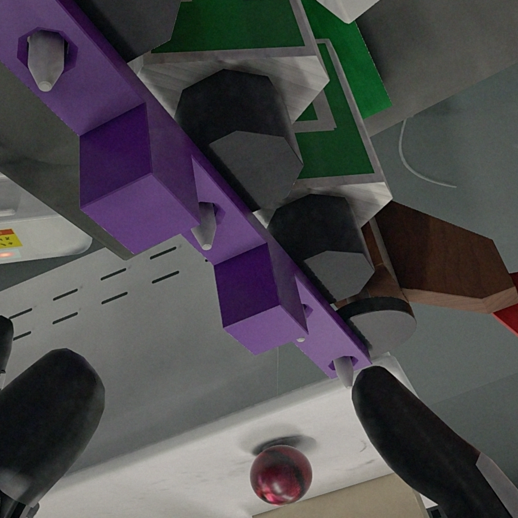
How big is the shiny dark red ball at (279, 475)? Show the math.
Physical span ~ 7.1 cm
Opposite edges: (249, 475), (312, 475)
Span in pixels = 312 - 249 = 63 px
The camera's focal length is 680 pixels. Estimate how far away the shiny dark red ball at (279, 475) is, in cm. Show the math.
Distance from the camera = focal length * physical span / span in pixels = 680 * 7.1 / 63 = 76.6 cm
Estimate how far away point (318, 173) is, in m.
0.209
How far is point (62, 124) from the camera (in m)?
0.314
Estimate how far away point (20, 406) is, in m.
0.097
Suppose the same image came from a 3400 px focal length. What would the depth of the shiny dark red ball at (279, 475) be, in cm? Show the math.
Distance from the camera = focal length * physical span / span in pixels = 3400 * 7.1 / 63 = 383.2 cm
